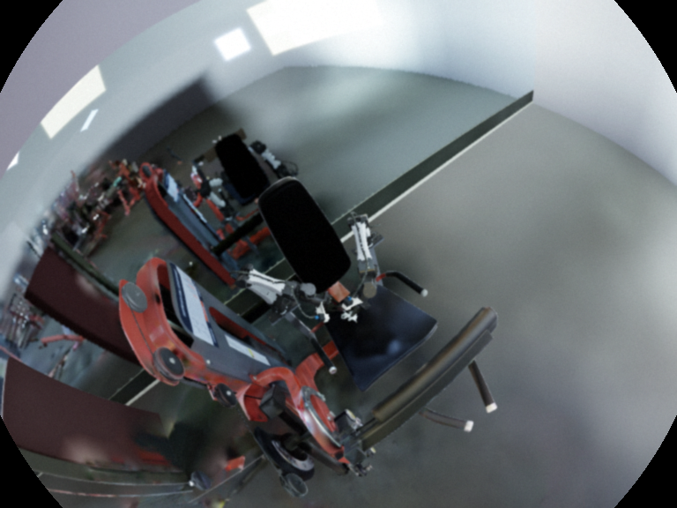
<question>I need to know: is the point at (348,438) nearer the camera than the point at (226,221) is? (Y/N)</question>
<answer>Y</answer>
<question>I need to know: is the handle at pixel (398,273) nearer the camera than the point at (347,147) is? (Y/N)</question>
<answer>Y</answer>
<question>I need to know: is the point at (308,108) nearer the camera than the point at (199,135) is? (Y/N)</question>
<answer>N</answer>
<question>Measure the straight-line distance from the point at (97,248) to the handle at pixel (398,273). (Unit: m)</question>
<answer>1.83 m</answer>
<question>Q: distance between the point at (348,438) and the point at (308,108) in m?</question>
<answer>1.72 m</answer>
